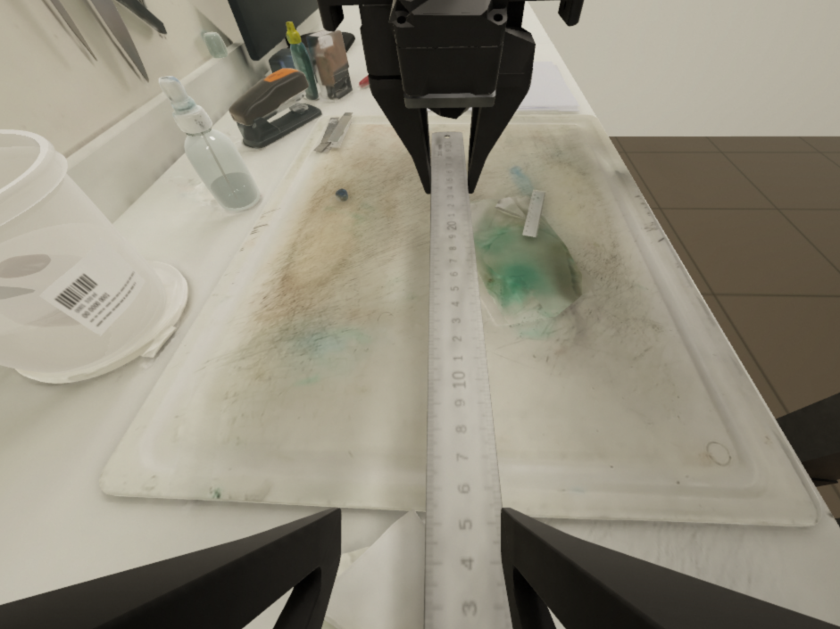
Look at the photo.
Q: Approach-axis distance from fingertips to the green stained sheet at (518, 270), please. (Unit: cm)
A: 18.7 cm.
Q: Please say if the spot at (611, 490) is on the left or right of the tool.
A: Right.
Q: Need to align with the clear spray bottle near (215, 166): what's my horizontal and vertical correction, in cm?
A: 21.2 cm to the left; 21.0 cm up.
Q: What's the hand-relative offset to the spot at (429, 561), in cm?
A: 0.2 cm to the right; 1.4 cm down; 0.8 cm forward.
Q: how far till the fingertips are even with the clear spray bottle near (215, 166)
(Unit: cm)
A: 21.7 cm.
Q: pointing line of jaws within 5 cm of the green stained sheet
(Y/N)
A: N.
Q: How far from the tips of my gripper is the spot at (520, 70), in cm?
A: 17.4 cm.
Q: From the tips of the fingers, how far forward along the approach axis is the spot at (611, 490), in cm?
A: 9.0 cm.
